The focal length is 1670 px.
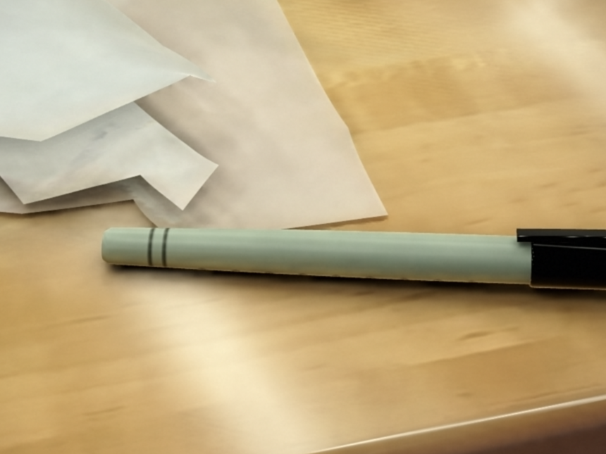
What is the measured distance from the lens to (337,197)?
1.226 ft

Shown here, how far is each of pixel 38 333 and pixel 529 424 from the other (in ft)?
0.33

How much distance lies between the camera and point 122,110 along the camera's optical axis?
386 mm

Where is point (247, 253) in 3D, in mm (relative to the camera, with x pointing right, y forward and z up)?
(-12, 348, -6)

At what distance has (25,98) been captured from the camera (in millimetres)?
372

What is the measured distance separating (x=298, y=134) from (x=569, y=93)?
0.07 metres

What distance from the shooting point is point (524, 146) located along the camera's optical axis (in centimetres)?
39.1

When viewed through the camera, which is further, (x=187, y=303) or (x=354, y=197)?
(x=354, y=197)

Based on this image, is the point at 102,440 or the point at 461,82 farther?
the point at 461,82

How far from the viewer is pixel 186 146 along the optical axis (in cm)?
37.3

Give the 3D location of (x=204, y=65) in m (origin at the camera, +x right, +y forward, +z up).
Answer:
(-0.024, 0.413, 0.040)

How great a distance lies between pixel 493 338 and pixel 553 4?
134 millimetres

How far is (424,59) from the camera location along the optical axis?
42.0cm

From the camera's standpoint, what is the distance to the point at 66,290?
0.35m

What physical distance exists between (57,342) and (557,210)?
0.12 meters

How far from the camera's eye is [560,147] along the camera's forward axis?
39.1 centimetres
